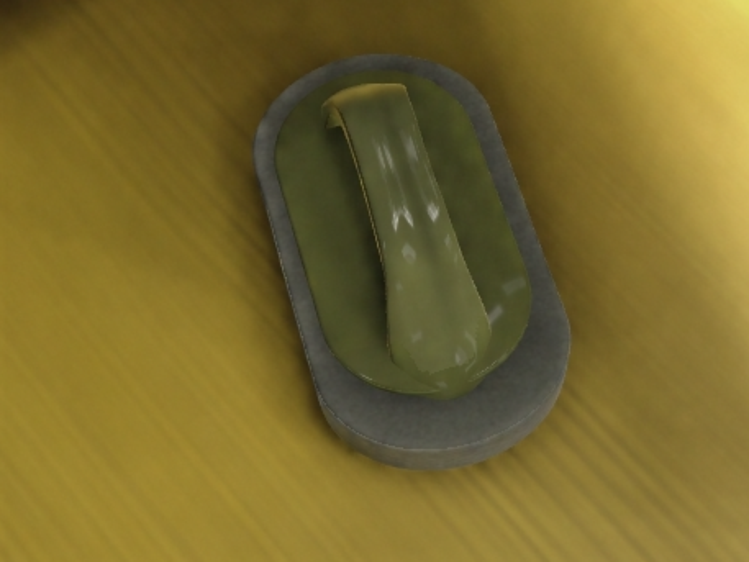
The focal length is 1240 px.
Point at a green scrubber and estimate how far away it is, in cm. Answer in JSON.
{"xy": [397, 233], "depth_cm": 34.5}
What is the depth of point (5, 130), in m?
0.416
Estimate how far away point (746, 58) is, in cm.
44.2
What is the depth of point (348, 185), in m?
0.380
